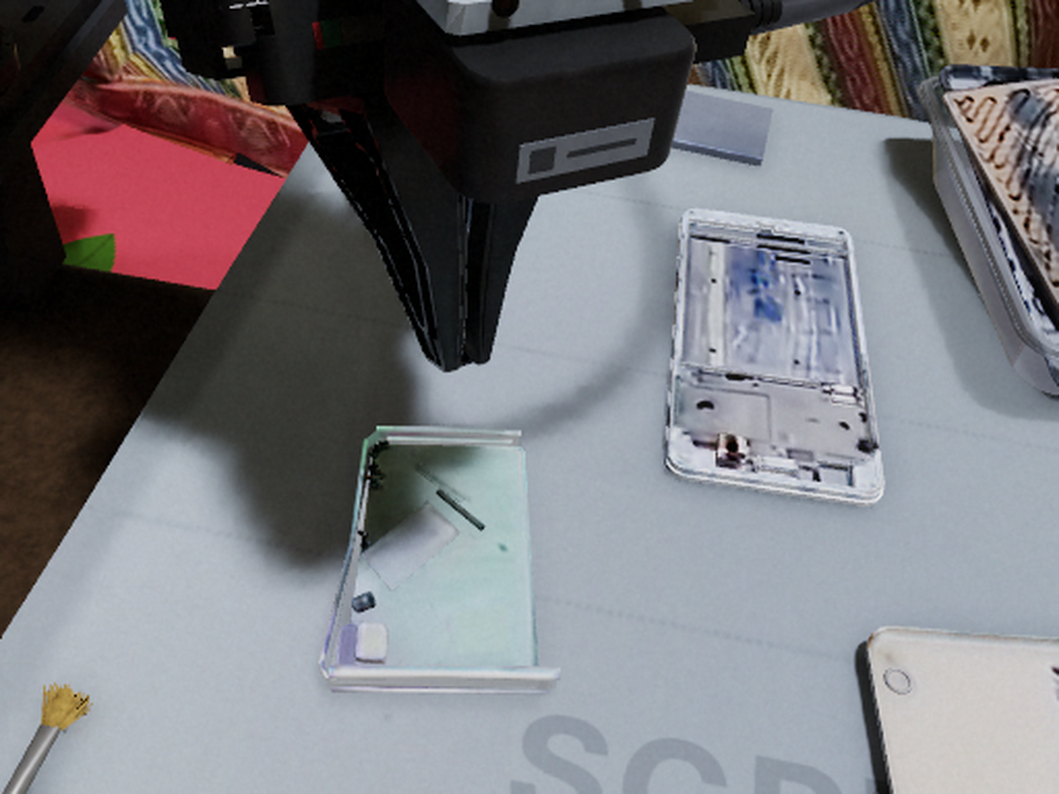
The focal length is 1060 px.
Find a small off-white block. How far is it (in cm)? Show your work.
Location: (369, 648)
Opposite edges: (370, 663), (374, 622)
Size in pixels = sqrt((374 - 370)^2 + (663 - 622)^2) = 41 px
True size: about 1.1 cm
Depth = focal length * true size / size in pixels = 1060 * 1.1 / 41 = 28.4 cm
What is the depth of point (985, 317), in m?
0.39
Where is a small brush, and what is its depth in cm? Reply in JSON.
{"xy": [25, 772], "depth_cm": 24.6}
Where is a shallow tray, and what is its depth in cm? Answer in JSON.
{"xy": [460, 602], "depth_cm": 28.9}
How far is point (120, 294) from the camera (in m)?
0.51
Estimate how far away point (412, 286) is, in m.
0.28
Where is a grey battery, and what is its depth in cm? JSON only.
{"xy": [710, 123], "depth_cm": 46.0}
